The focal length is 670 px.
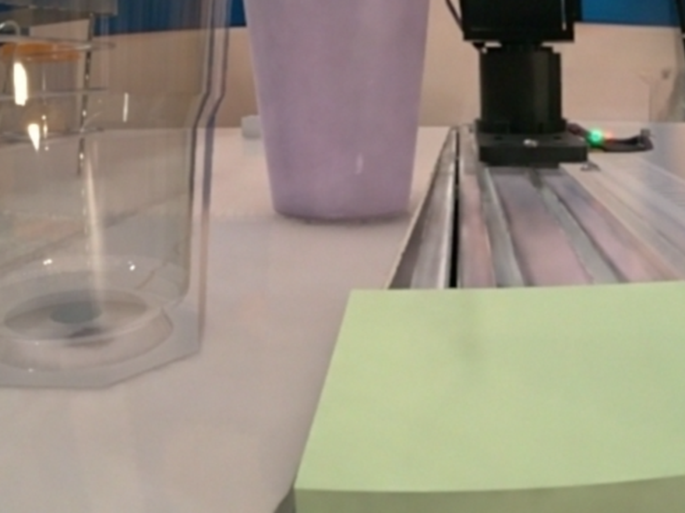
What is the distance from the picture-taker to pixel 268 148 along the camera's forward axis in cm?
27.6

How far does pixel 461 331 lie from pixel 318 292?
2.69 inches

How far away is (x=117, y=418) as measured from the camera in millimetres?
116

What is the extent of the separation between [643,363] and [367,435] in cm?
4.9

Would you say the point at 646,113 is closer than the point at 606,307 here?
No

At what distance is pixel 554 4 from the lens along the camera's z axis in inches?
16.18

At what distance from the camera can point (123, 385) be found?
0.13 metres

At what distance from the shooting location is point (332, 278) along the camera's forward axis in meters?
0.20

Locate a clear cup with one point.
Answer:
(106, 183)

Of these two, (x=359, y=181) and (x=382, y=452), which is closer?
(x=382, y=452)

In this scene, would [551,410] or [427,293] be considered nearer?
[551,410]

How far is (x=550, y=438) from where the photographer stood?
0.09 meters

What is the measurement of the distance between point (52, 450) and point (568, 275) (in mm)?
150

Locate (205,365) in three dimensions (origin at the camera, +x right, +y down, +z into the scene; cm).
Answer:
(-2.9, 2.3, 14.0)

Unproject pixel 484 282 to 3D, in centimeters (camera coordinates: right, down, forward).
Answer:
(4.1, 0.8, 19.1)

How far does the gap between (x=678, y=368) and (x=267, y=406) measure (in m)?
0.07

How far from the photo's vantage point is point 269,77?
260 mm

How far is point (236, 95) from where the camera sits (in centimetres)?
83.8
